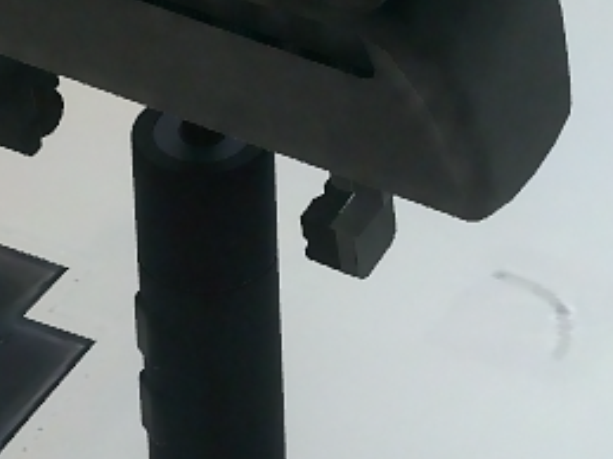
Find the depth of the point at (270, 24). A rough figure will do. It's roughly 4ft from the lens.
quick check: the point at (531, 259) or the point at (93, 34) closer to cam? Closer: the point at (93, 34)
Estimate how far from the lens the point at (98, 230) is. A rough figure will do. About 6ft.
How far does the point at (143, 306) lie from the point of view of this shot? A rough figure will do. Roughly 5ft from the viewpoint.
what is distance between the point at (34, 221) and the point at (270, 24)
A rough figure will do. roughly 1ft
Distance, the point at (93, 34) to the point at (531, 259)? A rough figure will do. Straight line: 1ft.
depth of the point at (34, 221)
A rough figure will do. The camera is 6ft from the point at (34, 221).
